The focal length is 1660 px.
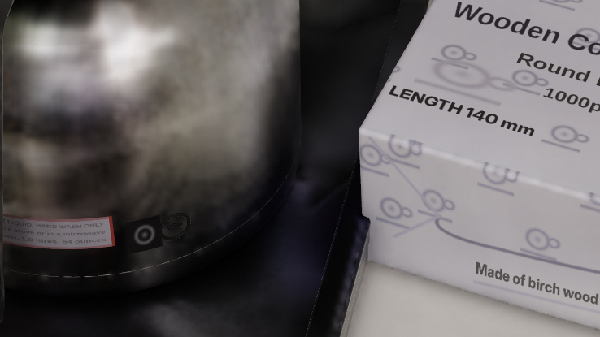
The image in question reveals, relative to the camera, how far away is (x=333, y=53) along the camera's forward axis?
0.714m

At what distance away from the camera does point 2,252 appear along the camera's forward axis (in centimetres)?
52.8

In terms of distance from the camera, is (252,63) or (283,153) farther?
(283,153)

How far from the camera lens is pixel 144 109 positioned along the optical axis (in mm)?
552

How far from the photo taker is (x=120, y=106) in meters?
0.549

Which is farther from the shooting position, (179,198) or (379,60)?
(379,60)

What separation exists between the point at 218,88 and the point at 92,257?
0.079 meters

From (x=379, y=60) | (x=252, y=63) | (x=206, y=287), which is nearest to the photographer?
(x=252, y=63)

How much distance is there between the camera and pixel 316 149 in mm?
669

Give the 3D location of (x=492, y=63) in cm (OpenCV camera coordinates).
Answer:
(7.2, -3.9, 62.2)

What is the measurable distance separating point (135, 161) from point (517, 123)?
14.0 centimetres

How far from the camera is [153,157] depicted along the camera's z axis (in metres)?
0.565

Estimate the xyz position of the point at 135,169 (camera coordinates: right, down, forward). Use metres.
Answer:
(-0.056, 0.000, 0.565)

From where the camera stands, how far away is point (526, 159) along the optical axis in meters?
0.584

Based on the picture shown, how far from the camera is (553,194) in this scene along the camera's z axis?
0.576 m

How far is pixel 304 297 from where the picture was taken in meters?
0.609

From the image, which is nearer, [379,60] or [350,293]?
[350,293]

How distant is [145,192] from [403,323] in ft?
0.370

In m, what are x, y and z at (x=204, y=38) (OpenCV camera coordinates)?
(-0.032, -0.044, 0.557)

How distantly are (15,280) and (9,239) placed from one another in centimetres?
2.2

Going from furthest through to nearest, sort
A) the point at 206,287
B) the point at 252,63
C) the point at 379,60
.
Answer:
the point at 379,60
the point at 206,287
the point at 252,63

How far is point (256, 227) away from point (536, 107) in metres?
0.114

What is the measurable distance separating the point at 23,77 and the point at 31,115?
0.013 m
